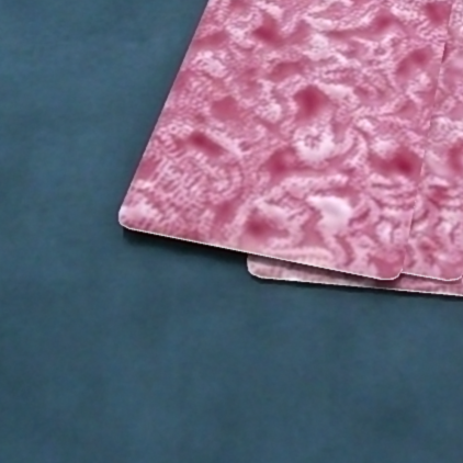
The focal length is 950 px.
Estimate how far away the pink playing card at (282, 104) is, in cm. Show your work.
True size ≈ 5.7 cm
Opposite edges: (173, 82), (427, 133)
Apparent size = √((427 - 173)² + (133 - 82)²) = 259 px
Depth = focal length · true size / apparent size = 950 · 5.7 / 259 = 20.9 cm
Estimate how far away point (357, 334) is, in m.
0.175
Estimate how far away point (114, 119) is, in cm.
20.8
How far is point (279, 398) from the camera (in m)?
0.167
